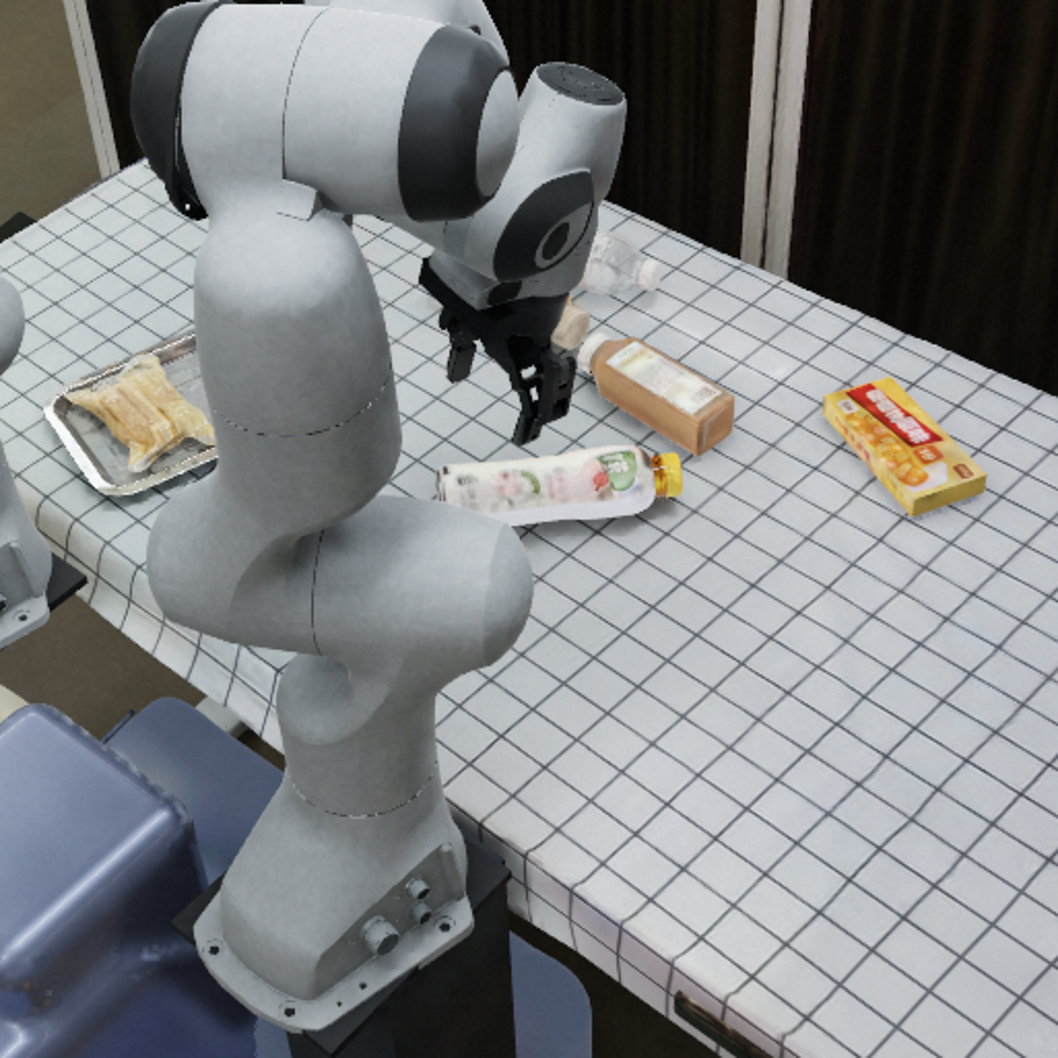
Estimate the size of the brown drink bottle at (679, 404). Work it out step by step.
Physical span ≈ 15.0 cm
Opposite edges: (594, 353), (729, 434)
Span in pixels = sqrt((729 - 594)^2 + (434 - 353)^2) = 157 px
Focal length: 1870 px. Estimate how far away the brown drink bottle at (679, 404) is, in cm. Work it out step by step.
Distance from the camera = focal length * physical span / span in pixels = 1870 * 15.0 / 157 = 178.7 cm
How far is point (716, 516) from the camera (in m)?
1.68
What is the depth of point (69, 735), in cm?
155.0
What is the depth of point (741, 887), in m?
1.40
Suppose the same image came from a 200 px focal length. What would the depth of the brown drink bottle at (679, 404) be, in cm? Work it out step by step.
Distance from the camera = focal length * physical span / span in pixels = 200 * 15.0 / 157 = 19.1 cm
